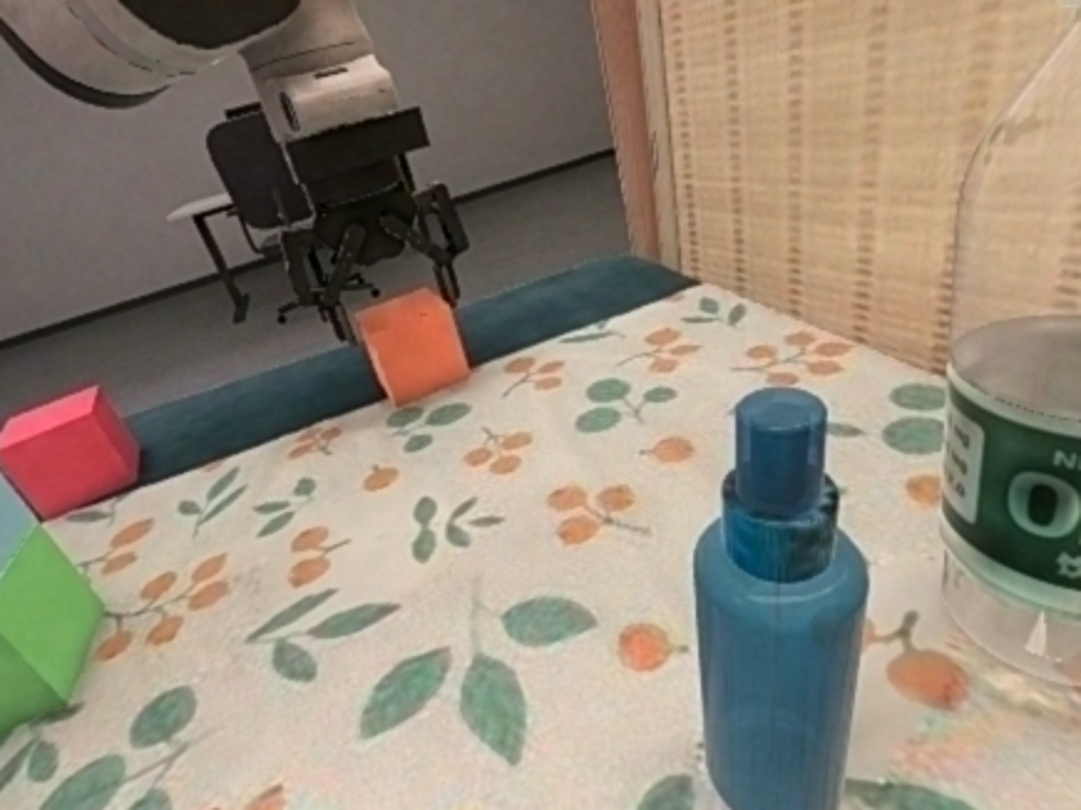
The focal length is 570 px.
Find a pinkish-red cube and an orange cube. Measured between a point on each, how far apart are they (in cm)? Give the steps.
Pinkish-red cube: pixel (75, 433), depth ≈ 45.3 cm
Orange cube: pixel (408, 354), depth ≈ 47.2 cm
Gap across the image ≈ 26.9 cm
Depth gap = 47.2 - 45.3 = 1.9 cm
Distance = sqrt(gap across the image^2 + depth gap^2) = sqrt(26.9^2 + 1.9^2) = 27.0 cm
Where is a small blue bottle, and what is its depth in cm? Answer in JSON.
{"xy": [793, 654], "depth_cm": 13.8}
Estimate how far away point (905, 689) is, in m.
0.203
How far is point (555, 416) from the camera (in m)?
0.416
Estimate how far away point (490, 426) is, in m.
0.425
